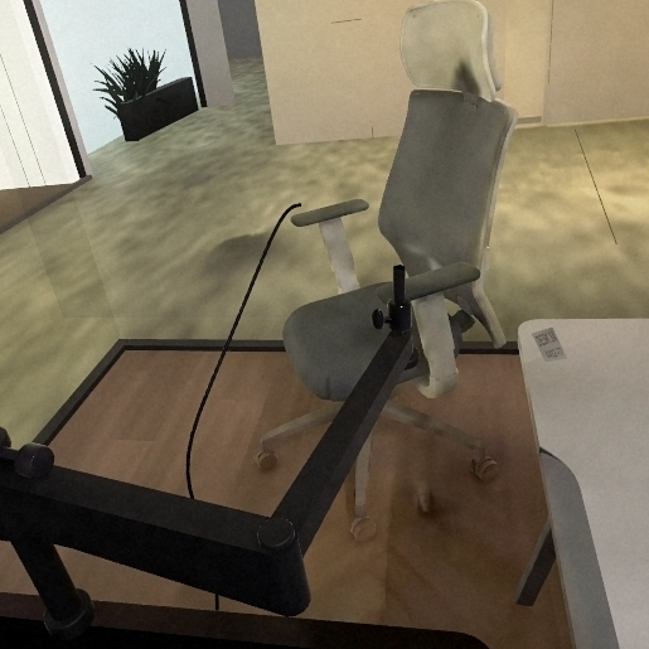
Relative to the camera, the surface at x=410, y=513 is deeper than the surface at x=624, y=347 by 26.9 in.
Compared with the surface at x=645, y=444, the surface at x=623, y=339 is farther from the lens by 7.4 in.
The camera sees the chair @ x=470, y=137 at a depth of 57.6 in.
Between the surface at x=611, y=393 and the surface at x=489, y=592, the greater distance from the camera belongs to the surface at x=489, y=592.
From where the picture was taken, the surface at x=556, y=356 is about 36.7 in away.
